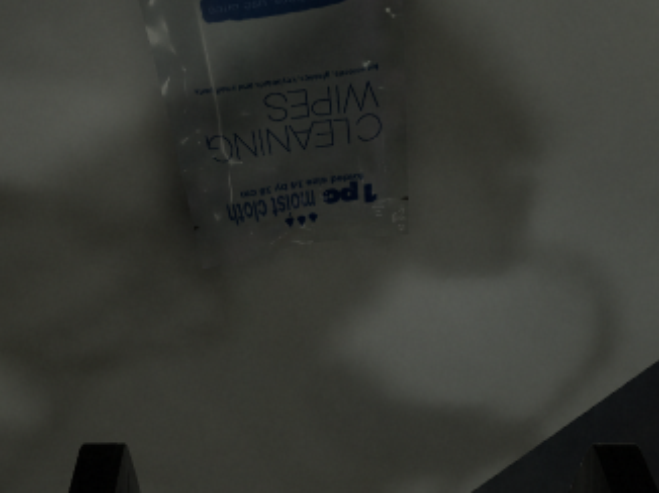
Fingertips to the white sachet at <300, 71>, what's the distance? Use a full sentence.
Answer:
The distance separating the white sachet at <300, 71> from the fingertips is 8.3 centimetres.
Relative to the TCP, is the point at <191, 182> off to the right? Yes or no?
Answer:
no
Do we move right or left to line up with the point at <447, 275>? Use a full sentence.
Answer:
With the gripper as reference, the point at <447, 275> sits to the right.
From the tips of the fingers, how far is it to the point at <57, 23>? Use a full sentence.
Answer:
Measured at the fingertips, my distance to the point at <57, 23> is 11.0 centimetres.
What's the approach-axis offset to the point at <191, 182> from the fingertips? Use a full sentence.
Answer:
The fingertips would draw even with the point at <191, 182> after a forward move of 7.5 centimetres.
